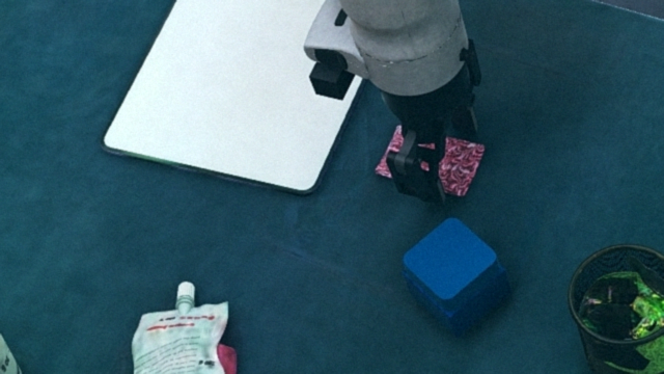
Work out how far point (482, 117) is from the camera's viewpoint. Give it in m.

1.53 metres

Camera distance of the mesh container seen at (597, 366) (m)?

1.34 metres

What's the range from the camera to the blue block seen at (442, 257) (m)?

1.39 metres

how far away is point (119, 65) from the camera in this shot
Give it in m.

1.67 metres

Check which of point (557, 337) and point (12, 113) is farther from the camera.

point (12, 113)

What's the as-the-crow-flies distance from point (12, 113) to the mesh container seen at (597, 366) (m)?

0.65 metres

I'd like the distance from the camera to point (307, 318). Give it in m.

1.46 metres

does the camera sit more than 4 metres from point (534, 91)

no

